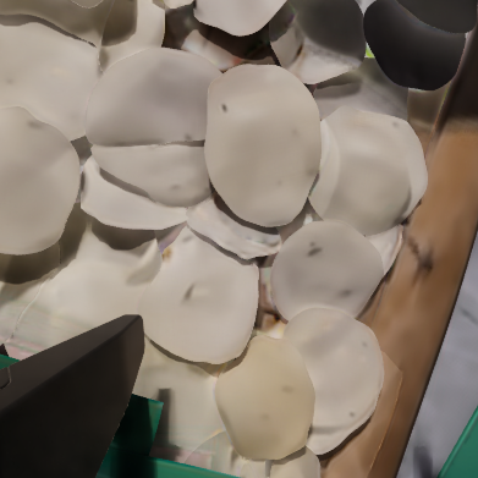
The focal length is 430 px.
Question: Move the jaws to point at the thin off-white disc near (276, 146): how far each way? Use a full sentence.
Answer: For a straight-on approach to the thin off-white disc near (276, 146), shift the end effector 9 millimeters left and 44 millimeters up.

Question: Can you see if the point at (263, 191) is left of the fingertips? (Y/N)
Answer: Y

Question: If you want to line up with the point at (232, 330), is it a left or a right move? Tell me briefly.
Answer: The point at (232, 330) is positioned to the gripper's left.

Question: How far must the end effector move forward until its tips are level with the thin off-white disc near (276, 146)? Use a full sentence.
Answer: Looking down the gripper's axis, the fingertips are behind the thin off-white disc near (276, 146) by 54 millimeters.

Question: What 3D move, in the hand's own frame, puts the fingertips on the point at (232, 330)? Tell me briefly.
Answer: You'd move 25 millimeters left, 17 millimeters down and 36 millimeters forward.

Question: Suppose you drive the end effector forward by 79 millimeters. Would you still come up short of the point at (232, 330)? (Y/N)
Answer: N

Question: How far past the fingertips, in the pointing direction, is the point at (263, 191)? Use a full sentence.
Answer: The fingertips would draw level with the point at (263, 191) after a forward move of 53 millimeters.

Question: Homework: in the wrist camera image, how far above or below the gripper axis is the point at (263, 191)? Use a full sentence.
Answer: The up/down move of the end effector in its own frame that lines it up with the point at (263, 191) is 28 millimeters up.

